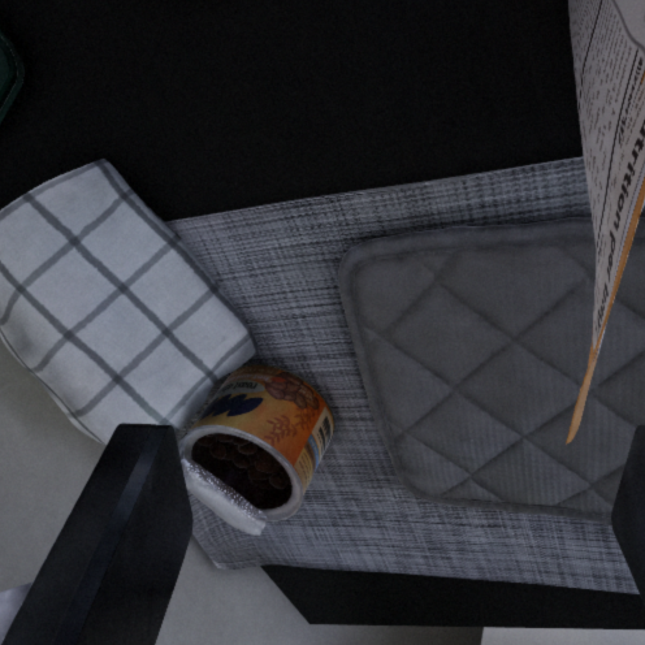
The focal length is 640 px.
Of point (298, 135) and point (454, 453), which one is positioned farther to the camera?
point (454, 453)

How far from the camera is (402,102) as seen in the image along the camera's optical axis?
29.3 centimetres

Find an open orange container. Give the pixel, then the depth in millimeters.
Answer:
(290, 429), 393 millimeters

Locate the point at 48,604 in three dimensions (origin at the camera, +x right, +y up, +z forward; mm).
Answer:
(-28, -29, 67)

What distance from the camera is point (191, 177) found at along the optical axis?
36.1 centimetres

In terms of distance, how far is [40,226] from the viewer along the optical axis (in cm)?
35.9

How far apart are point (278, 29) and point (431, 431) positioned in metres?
0.241

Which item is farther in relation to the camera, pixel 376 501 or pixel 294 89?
pixel 376 501

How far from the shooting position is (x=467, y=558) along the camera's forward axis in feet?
1.569

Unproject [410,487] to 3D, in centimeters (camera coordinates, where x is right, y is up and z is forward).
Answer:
(6.1, -11.5, 43.8)

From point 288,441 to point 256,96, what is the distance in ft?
0.643

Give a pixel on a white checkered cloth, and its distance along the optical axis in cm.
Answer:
(102, 359), 37.9 cm

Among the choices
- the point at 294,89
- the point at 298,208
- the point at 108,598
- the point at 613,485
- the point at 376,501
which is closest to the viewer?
the point at 108,598

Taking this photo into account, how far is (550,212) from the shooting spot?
296 mm

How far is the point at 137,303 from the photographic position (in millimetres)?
385

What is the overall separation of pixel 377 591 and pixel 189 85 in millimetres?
436

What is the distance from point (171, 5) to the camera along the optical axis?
306mm

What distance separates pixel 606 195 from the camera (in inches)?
5.81

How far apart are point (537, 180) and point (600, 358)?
10.0cm
